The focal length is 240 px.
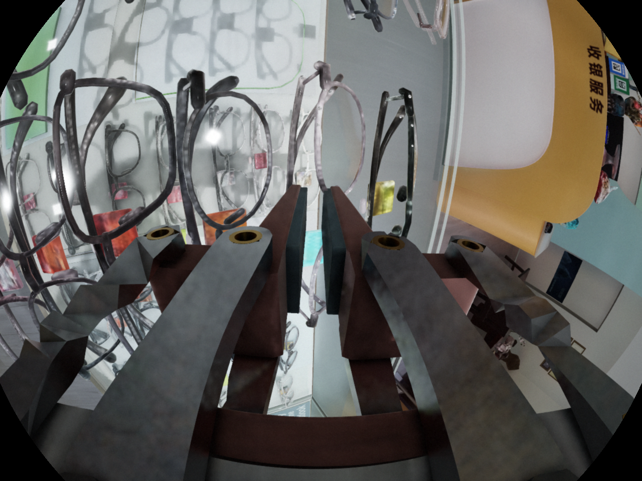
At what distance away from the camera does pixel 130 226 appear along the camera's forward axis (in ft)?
0.25

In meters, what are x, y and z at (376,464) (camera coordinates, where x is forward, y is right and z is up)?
(0.014, 0.005, -0.019)

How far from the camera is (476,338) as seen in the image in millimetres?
21

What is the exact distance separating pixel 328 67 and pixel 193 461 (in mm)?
108

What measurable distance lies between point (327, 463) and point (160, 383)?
1.5cm

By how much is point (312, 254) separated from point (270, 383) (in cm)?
10.0

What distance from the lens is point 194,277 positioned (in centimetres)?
2.9

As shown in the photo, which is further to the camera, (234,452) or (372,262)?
(372,262)

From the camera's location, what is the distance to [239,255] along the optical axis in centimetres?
3.5

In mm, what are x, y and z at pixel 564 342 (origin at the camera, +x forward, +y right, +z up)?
(19, 34, -14)

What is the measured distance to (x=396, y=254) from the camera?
0.124ft

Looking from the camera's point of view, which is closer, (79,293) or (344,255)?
(79,293)

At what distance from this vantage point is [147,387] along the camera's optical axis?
1.4 centimetres

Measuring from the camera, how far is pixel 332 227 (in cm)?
6.2

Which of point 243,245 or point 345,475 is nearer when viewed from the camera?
point 345,475

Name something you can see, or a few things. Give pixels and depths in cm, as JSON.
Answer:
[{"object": "charcoal eyeglass frames", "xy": [386, 10], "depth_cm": 8.7}, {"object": "translucent eyeglass frames", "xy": [335, 109], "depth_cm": 9.0}, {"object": "dark eyeglass frames", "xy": [229, 136], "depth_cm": 8.1}, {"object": "black frames", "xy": [97, 132], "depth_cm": 5.5}, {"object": "clear pink eyeglass frames", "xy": [441, 26], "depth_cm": 9.4}]

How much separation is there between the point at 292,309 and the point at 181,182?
0.239 ft

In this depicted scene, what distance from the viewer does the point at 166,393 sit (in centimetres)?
1.4
